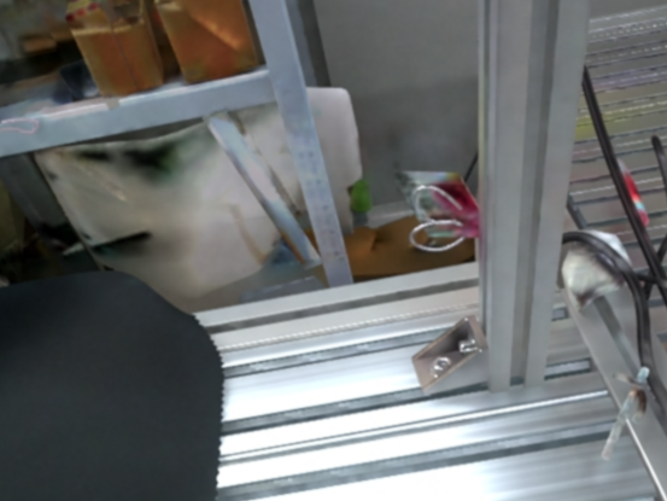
What margin of depth does pixel (580, 163) have over pixel (507, 349) (centimetres)? Answer in a sentence.
Answer: Pixel (580, 163) is 24.5 cm farther back.
What's the distance between pixel (507, 349) and pixel (290, 204) (centimetres)? Tell me briefly.
Answer: approx 95.6 cm
distance camera pixel (410, 449)
Give it in centimetres. Tell me briefly.
Answer: About 30.6 cm from the camera.
How far does pixel (458, 419) lie from the point of view of this shot (centimetres)? Tell me briefly.
Answer: About 31.5 cm from the camera.
Which is closer: pixel (316, 40), pixel (290, 204)? Tell me briefly.
Answer: Pixel (290, 204), I think.
How much distance separates the camera from pixel (328, 395) (centimetres)? Tell me briefly.
Answer: 34.2 cm from the camera.
